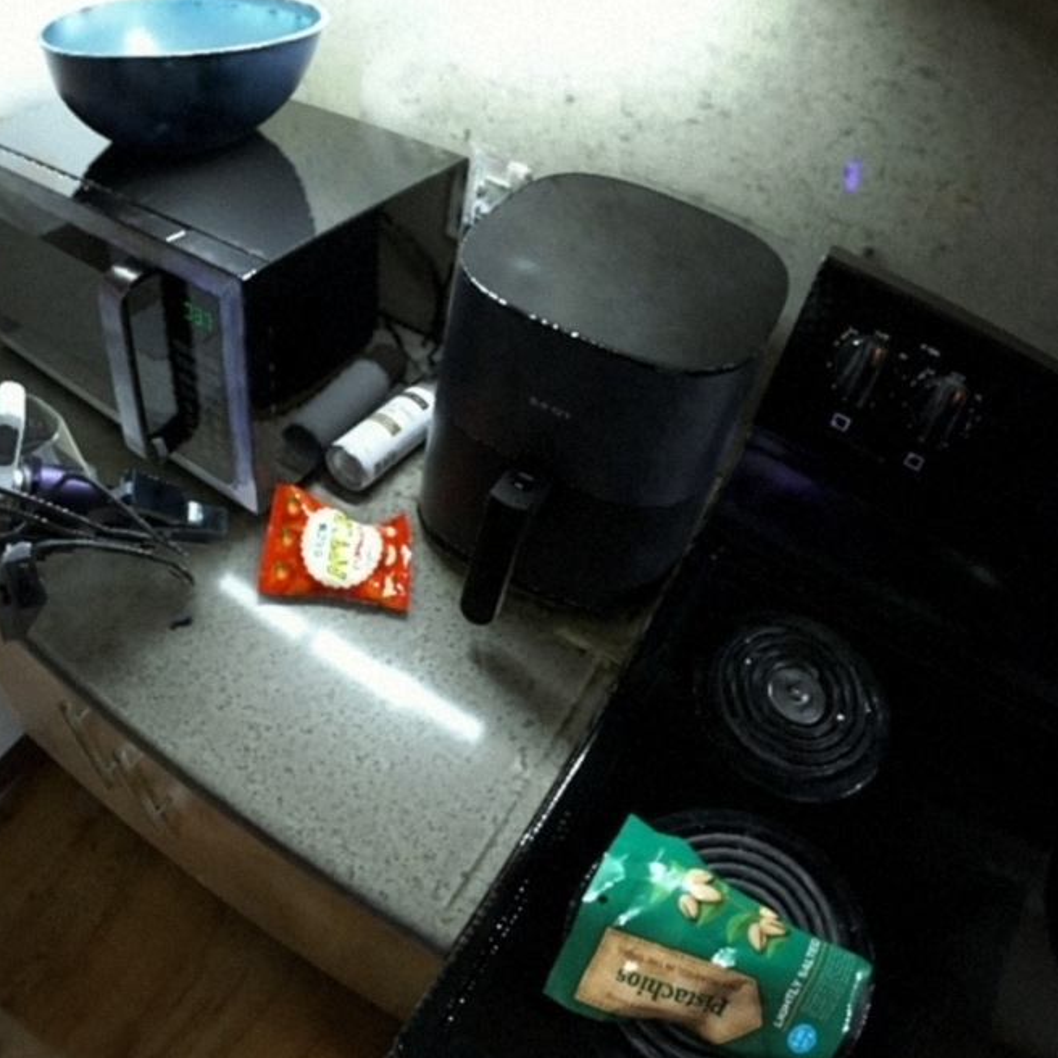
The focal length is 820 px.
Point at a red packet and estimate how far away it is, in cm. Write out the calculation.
Location: (358, 565)
Edge pixels: (266, 537), (409, 555)
Size in the image = √((409 - 266)² + (555 - 537)²) = 144 px
Actual size ≈ 13.2 cm
Distance from the camera = focal length × actual size / size in the image = 820 × 13.2 / 144 = 75.2 cm
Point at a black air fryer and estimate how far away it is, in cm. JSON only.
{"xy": [605, 444], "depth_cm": 60.9}
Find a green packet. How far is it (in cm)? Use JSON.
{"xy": [789, 974], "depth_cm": 43.3}
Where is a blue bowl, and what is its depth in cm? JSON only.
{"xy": [220, 45], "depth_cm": 78.4}
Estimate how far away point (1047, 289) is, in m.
0.62
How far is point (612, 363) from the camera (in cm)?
56.4
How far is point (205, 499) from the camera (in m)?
0.77
